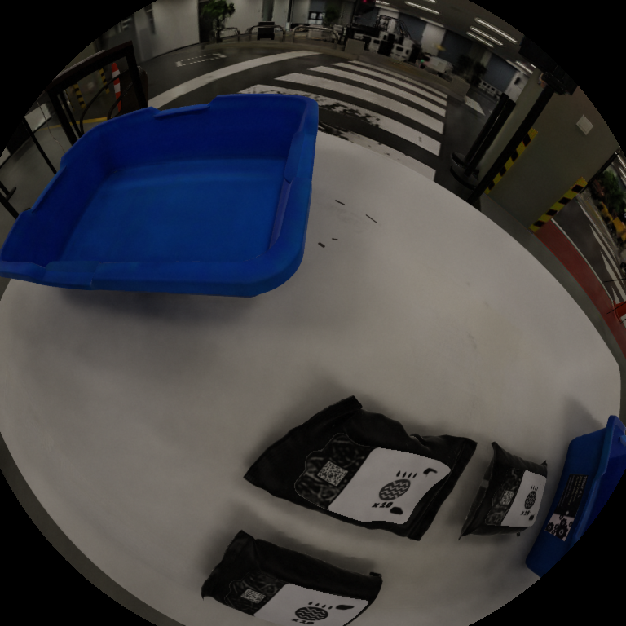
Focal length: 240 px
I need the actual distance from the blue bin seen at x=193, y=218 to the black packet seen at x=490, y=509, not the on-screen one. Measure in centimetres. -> 37 centimeters
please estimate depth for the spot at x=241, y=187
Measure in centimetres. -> Approximately 22 centimeters.
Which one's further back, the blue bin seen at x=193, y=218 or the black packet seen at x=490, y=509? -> The blue bin, I'd say.
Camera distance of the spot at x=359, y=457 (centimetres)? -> Maybe 11 centimeters.
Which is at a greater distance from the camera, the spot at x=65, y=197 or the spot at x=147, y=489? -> The spot at x=65, y=197 is deeper.
